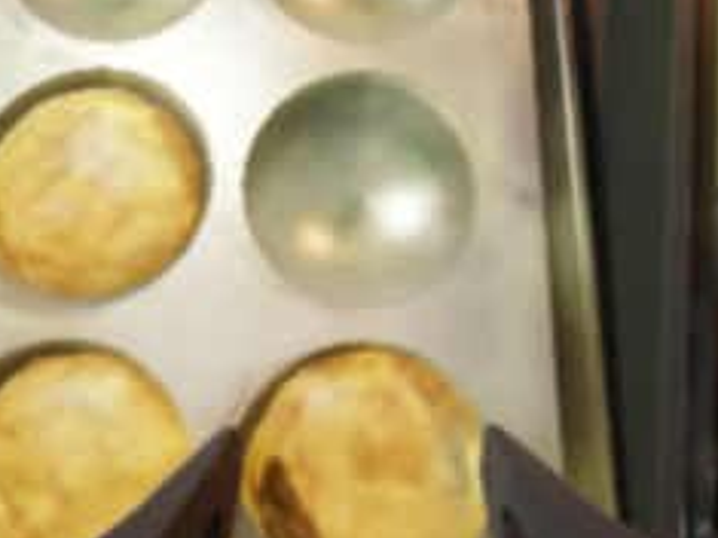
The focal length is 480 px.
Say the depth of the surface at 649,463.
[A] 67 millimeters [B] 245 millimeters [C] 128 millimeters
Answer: [C] 128 millimeters
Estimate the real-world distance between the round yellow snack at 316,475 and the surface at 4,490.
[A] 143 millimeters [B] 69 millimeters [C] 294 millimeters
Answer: [B] 69 millimeters
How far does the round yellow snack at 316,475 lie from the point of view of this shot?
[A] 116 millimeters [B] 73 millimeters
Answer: [A] 116 millimeters
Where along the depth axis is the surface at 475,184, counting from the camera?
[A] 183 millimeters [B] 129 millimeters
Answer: [B] 129 millimeters
